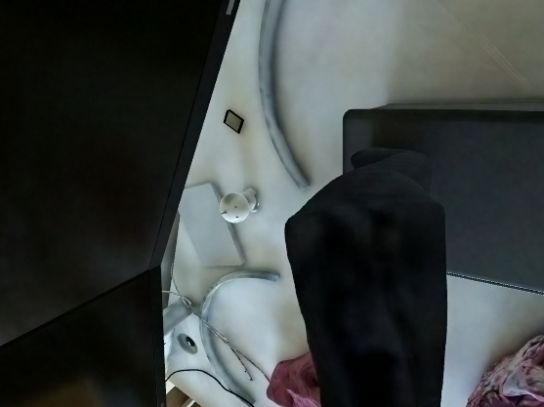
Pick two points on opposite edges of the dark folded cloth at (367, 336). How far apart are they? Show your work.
Actual size ≈ 3.5 cm
Opposite edges: (308, 345), (447, 325)
Size in the image = √((447 - 308)² + (345 - 325)²) = 140 px
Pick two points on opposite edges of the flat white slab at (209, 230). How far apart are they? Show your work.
Actual size ≈ 15.7 cm
Opposite edges: (192, 186), (223, 265)
Size in the image = √((223 - 192)² + (265 - 186)²) = 85 px
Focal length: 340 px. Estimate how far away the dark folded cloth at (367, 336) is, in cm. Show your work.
Depth = focal length · actual size / size in the image = 340 · 3.5 / 140 = 8.5 cm
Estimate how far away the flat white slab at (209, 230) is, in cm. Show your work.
Depth = focal length · actual size / size in the image = 340 · 15.7 / 85 = 62.8 cm
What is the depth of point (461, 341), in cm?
50.7
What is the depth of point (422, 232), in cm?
8.3
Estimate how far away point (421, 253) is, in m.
0.084
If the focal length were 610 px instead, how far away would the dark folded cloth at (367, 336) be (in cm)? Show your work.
Depth = focal length · actual size / size in the image = 610 · 3.5 / 140 = 15.2 cm
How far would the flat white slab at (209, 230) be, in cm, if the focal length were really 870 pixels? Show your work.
Depth = focal length · actual size / size in the image = 870 · 15.7 / 85 = 160.7 cm
